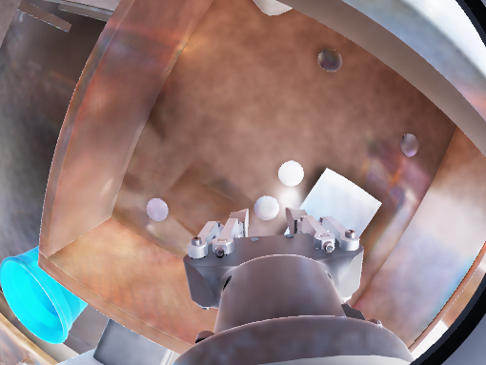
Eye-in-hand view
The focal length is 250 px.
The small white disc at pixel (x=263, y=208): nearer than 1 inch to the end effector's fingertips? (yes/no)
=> Yes
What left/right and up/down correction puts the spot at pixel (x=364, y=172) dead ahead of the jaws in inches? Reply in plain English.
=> 4.0 inches to the right and 1.4 inches up to line up with the spot at pixel (x=364, y=172).
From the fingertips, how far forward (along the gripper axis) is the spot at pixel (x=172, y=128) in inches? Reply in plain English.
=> 0.6 inches from the fingertips.
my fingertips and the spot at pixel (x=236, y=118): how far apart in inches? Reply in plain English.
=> I'd put it at 3.6 inches.
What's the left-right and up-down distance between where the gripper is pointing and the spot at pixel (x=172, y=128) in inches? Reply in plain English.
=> Slide 3.7 inches to the left and 3.1 inches up.
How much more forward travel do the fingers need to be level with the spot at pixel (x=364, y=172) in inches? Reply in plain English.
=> Close to 0.6 inches.
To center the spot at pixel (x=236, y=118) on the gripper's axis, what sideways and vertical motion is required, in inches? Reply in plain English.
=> The alignment correction needed for the spot at pixel (x=236, y=118) in gripper coordinates is 1.1 inches to the left and 3.4 inches up.
